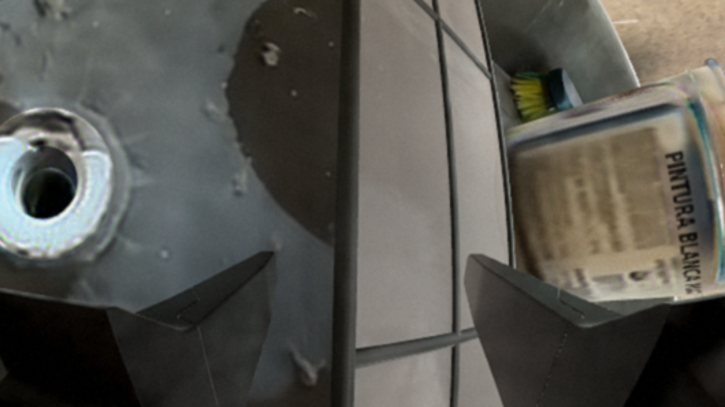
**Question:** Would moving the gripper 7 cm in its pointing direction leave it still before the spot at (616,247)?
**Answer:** yep

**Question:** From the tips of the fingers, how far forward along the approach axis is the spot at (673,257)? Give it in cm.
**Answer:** Approximately 6.2 cm.

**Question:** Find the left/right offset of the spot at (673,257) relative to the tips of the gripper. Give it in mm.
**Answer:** Just about 198 mm right.

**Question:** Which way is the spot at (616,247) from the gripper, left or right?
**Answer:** From what I can see, right.

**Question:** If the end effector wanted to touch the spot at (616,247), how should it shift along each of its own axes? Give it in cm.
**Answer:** Go 16.8 cm right, 3.8 cm down and 9.0 cm forward.

